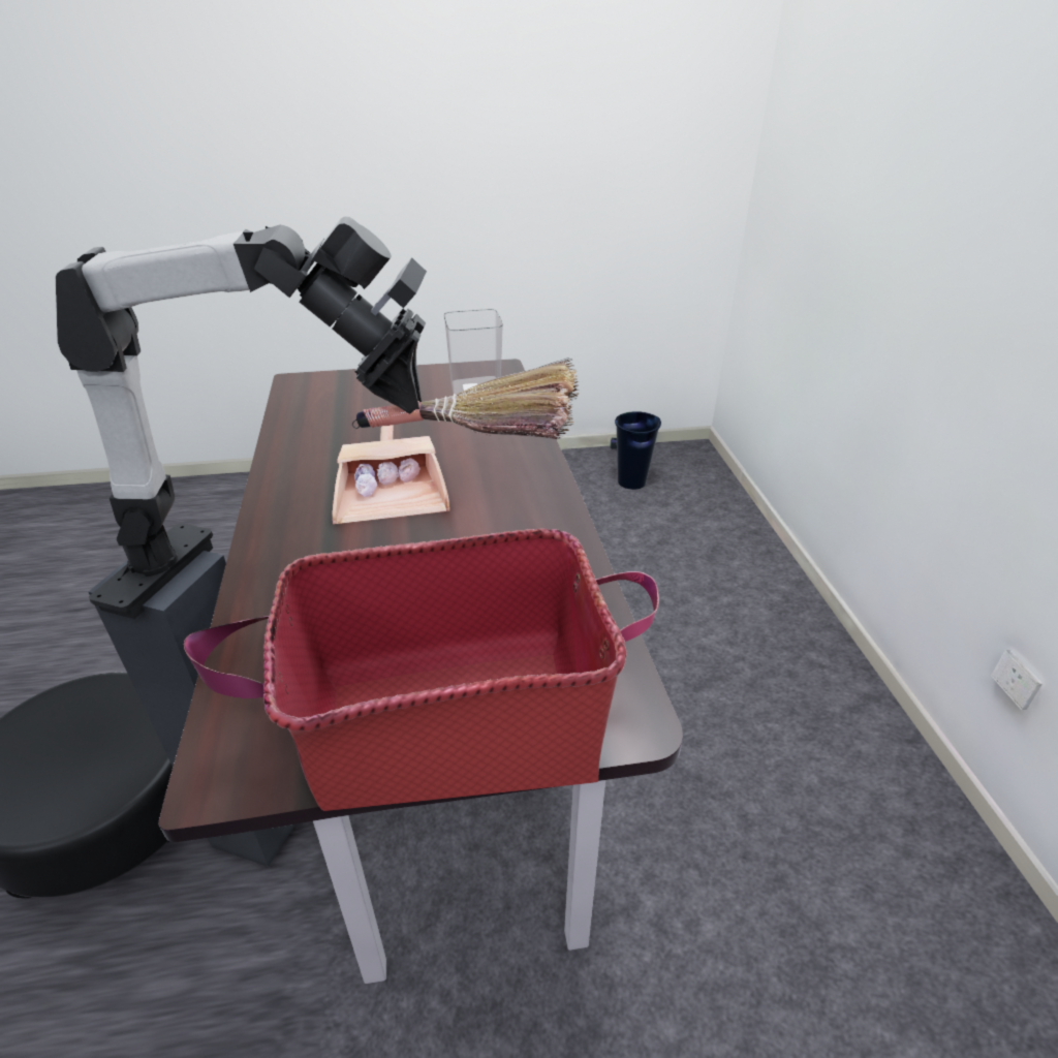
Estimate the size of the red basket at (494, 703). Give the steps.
Real size ≈ 43.1 cm
Edges: (217, 692), (626, 649)
Size in the image = sqrt((626 - 217)^2 + (692 - 649)^2) = 411 px
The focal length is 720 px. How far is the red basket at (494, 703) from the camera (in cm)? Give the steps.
Distance = focal length * real size / size in the image = 720 * 43.1 / 411 = 75.5 cm
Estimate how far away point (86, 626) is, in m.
2.06
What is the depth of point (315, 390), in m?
1.67
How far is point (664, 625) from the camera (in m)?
2.06
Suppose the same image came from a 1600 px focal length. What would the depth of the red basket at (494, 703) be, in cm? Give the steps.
Distance = focal length * real size / size in the image = 1600 * 43.1 / 411 = 167.8 cm
